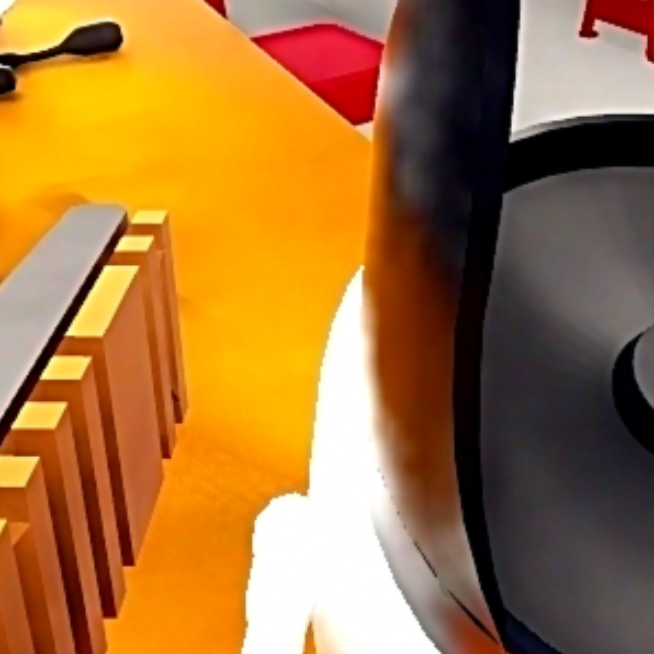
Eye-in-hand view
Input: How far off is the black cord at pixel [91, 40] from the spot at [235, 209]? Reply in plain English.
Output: Going straight from the spot at [235, 209] to the black cord at pixel [91, 40] covers 0.286 meters.
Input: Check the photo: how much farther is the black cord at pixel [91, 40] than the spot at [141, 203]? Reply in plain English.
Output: The depth of the black cord at pixel [91, 40] minus the depth of the spot at [141, 203] comes out to 0.197 meters.
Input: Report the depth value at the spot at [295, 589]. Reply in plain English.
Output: The distance from the camera to the spot at [295, 589] is 0.151 meters.
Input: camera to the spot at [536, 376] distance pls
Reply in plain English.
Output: The range from the camera to the spot at [536, 376] is 0.145 meters.
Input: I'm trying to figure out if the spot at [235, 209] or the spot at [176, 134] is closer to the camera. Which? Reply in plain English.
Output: Out of the spot at [235, 209] and the spot at [176, 134], closest to the camera is the spot at [235, 209].
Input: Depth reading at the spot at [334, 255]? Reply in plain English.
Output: The camera sees the spot at [334, 255] at a depth of 0.506 meters.
